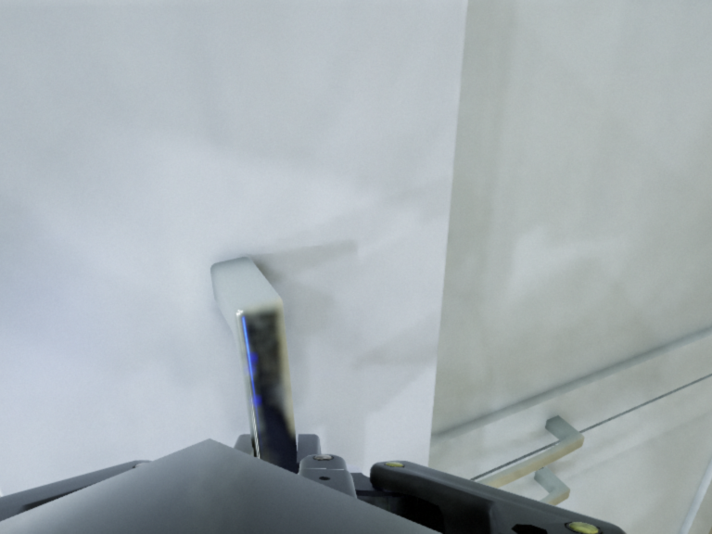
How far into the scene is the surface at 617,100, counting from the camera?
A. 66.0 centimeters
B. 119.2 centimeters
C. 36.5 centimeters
C. 36.5 centimeters
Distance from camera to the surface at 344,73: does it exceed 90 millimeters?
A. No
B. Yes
B. Yes
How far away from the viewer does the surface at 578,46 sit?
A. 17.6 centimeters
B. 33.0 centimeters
B. 33.0 centimeters
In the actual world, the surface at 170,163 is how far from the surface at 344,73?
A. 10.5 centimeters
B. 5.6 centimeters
B. 5.6 centimeters
